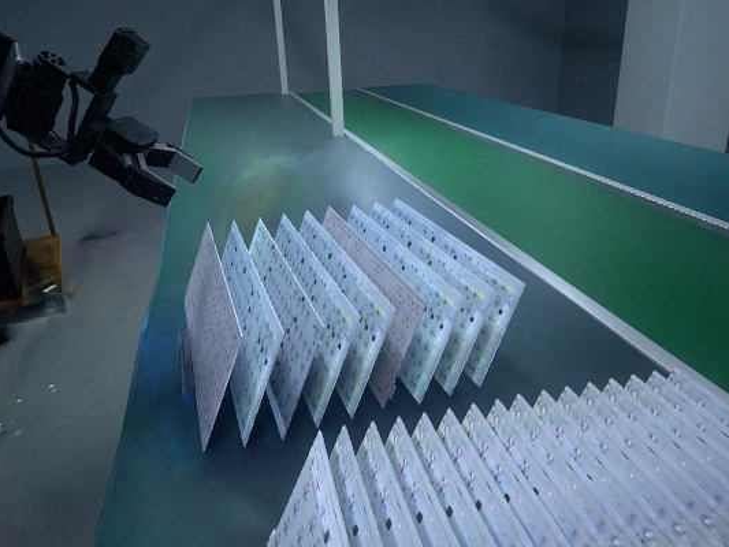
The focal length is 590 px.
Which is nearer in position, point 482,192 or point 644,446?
point 644,446

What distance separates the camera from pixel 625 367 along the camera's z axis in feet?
2.31

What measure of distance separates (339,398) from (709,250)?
2.596ft

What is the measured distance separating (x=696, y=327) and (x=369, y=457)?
2.015ft

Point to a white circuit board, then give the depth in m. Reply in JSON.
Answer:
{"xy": [212, 304], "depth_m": 0.689}

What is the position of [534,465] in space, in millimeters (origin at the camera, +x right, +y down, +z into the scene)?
(110, 124, 378)

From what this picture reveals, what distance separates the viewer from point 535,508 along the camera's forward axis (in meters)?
0.34

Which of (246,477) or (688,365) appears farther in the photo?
(688,365)

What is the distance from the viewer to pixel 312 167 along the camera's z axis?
1.78m

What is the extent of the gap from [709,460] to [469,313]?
0.29 meters

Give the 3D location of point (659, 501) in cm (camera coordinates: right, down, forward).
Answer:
(17.5, 13.5, 34.7)

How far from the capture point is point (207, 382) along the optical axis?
620 mm

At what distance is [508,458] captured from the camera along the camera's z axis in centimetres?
37.7

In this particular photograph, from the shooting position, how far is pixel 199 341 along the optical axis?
712 millimetres

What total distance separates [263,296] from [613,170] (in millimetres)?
1295

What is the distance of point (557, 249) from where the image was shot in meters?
1.10

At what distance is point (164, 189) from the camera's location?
678mm

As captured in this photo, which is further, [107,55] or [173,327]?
[173,327]
